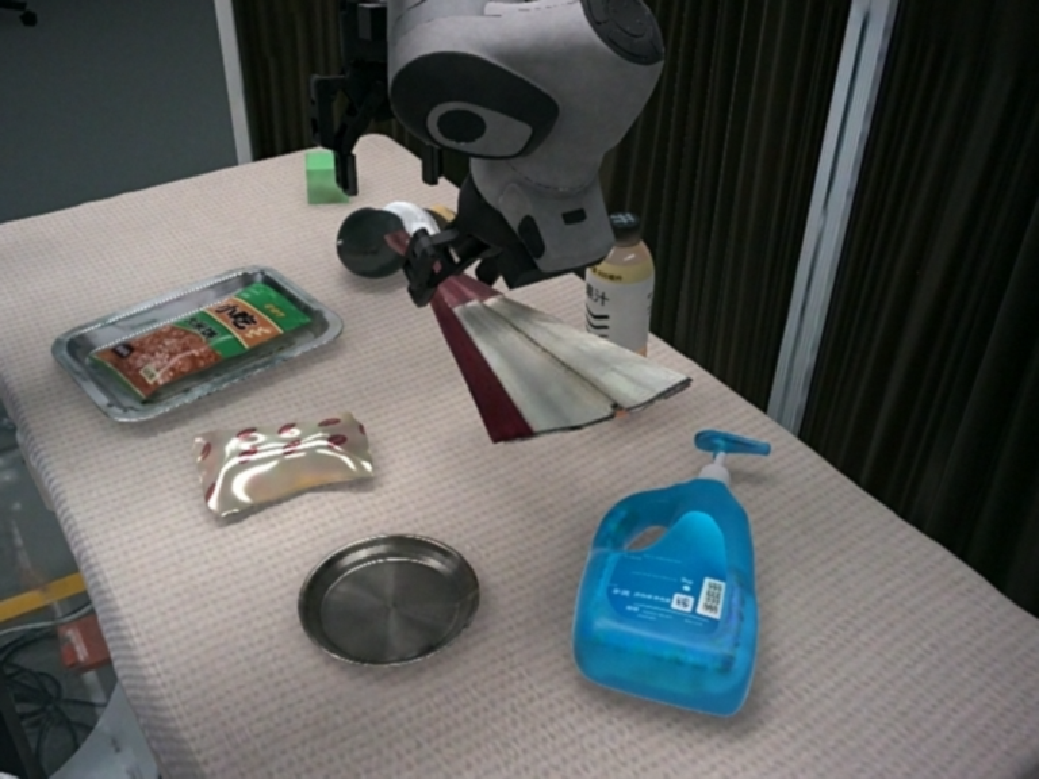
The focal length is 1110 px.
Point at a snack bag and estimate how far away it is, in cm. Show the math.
Position in the image: (221, 327)
Edge pixels: (115, 377), (288, 301)
Size in pixels = sqrt((288 - 115)^2 + (377 - 301)^2) = 189 px
Real size: about 20.5 cm
Distance from the camera = focal length * real size / size in pixels = 1110 * 20.5 / 189 = 120.4 cm
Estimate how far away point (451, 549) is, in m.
0.92
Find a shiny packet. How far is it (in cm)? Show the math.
Position in the image: (288, 456)
Edge pixels: (200, 477), (366, 435)
Size in pixels = sqrt((366 - 200)^2 + (477 - 435)^2) = 171 px
Real size: about 15.2 cm
Distance from the camera = focal length * real size / size in pixels = 1110 * 15.2 / 171 = 98.7 cm
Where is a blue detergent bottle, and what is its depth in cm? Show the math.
Position in the image: (644, 618)
Edge pixels: (588, 554), (754, 578)
Size in pixels = sqrt((754 - 588)^2 + (578 - 554)^2) = 168 px
Real size: about 12.8 cm
Distance from the camera = focal length * real size / size in pixels = 1110 * 12.8 / 168 = 84.6 cm
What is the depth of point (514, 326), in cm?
94.8
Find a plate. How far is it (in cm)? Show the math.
Position in the image: (416, 611)
Edge pixels: (297, 601), (478, 601)
Size in pixels = 478 - 297 = 181 px
Real size: about 14.3 cm
Distance from the camera = focal length * real size / size in pixels = 1110 * 14.3 / 181 = 87.7 cm
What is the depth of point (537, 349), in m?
0.92
